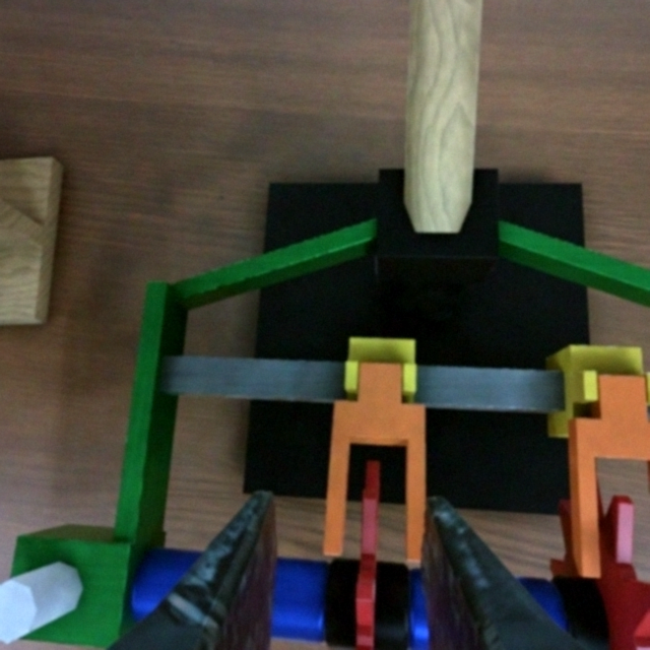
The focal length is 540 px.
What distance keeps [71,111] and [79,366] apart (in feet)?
0.571

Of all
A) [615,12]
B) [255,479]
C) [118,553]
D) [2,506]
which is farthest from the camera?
[615,12]

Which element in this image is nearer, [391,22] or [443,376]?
[443,376]

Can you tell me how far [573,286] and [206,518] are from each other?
229mm

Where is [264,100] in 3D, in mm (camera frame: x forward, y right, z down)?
(350, -39, -145)

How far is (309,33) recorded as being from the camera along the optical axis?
14.08 inches

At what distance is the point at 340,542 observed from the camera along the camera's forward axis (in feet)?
0.443

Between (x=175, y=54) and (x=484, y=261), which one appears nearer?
(x=484, y=261)

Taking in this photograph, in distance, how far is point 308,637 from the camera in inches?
6.14

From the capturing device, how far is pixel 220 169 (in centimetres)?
34.2

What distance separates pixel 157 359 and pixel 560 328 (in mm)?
199

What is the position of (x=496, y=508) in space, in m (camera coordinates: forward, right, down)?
(0.259, 0.081, 0.087)

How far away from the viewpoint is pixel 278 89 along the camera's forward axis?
0.350 meters

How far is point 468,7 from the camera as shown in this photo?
167 mm

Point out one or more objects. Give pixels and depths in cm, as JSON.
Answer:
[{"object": "pin", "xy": [17, 593], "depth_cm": 13.9}, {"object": "wheel", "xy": [358, 603], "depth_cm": 12.8}]

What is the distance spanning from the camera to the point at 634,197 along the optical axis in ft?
1.016

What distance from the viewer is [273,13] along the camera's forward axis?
1.194 ft

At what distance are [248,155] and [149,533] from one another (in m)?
0.242
